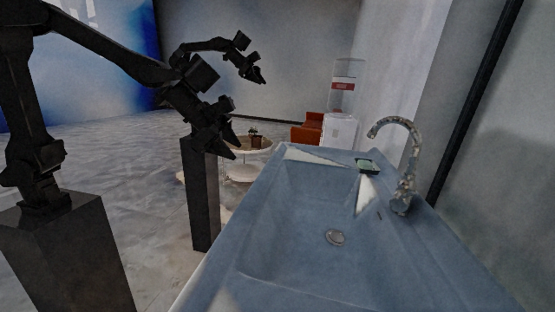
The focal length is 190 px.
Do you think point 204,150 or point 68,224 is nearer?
point 204,150

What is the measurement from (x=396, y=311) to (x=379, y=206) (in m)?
0.280

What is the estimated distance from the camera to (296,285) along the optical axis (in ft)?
1.514

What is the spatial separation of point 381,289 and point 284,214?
33.0 cm

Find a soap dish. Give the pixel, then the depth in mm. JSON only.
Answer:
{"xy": [365, 171], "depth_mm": 783}

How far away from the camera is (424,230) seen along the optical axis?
1.571 feet

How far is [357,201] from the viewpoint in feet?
2.442

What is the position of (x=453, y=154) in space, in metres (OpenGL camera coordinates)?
(0.619, 0.005, -0.683)

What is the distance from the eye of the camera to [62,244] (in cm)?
46.1

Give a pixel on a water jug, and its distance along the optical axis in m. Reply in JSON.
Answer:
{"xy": [349, 94], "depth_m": 1.637}

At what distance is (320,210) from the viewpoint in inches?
30.35

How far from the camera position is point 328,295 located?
0.449 meters

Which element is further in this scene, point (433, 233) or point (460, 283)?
point (433, 233)

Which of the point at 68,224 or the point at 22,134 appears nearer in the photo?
the point at 22,134

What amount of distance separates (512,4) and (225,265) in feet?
3.190

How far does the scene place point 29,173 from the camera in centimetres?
40.9

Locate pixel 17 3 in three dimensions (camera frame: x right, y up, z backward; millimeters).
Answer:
(-435, 255, -326)

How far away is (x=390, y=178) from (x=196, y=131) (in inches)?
36.95

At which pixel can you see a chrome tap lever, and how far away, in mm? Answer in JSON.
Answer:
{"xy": [402, 202], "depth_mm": 491}

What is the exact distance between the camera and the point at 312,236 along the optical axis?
638 mm
